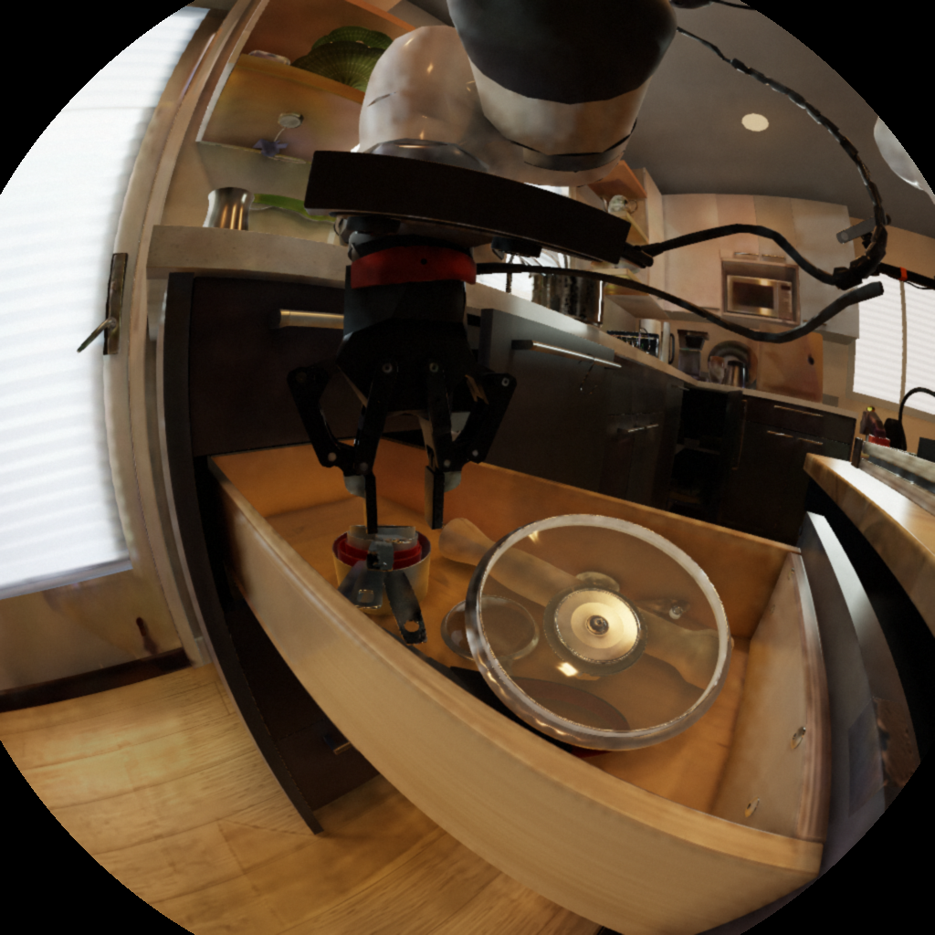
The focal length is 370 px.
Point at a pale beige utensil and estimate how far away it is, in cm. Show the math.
Location: (463, 547)
Edges: (450, 558), (476, 526)
Apparent size = √((476 - 450)² + (558 - 526)²) = 41 px
Actual size ≈ 4.1 cm
Distance = focal length × actual size / apparent size = 370 × 4.1 / 41 = 37.0 cm
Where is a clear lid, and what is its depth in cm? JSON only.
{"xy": [595, 646], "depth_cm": 19.9}
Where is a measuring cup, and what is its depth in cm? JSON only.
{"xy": [402, 532], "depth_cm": 29.0}
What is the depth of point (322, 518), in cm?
45.4
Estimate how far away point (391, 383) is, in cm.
19.7
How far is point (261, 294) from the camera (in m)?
0.268
